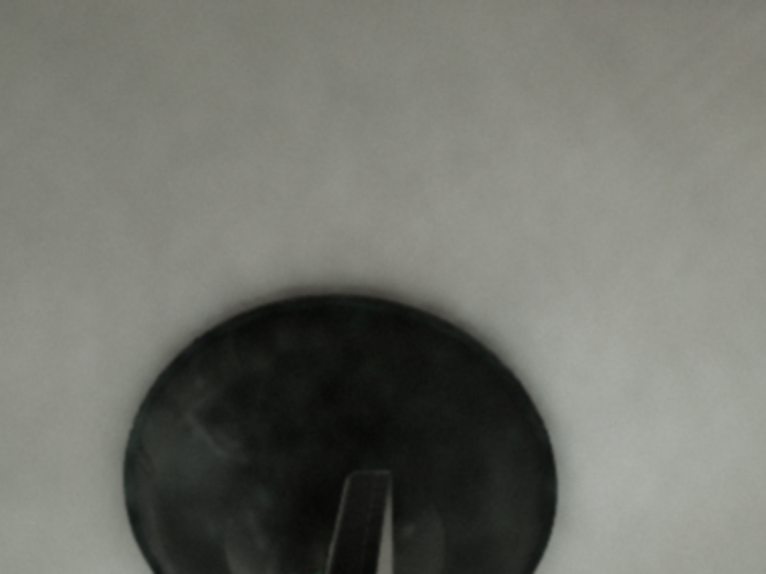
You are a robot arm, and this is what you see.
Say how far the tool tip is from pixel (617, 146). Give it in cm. The separation between the fingertips and pixel (617, 146) measures 7.7 centimetres.
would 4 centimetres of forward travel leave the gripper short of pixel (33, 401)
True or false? True
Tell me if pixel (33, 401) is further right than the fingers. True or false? False
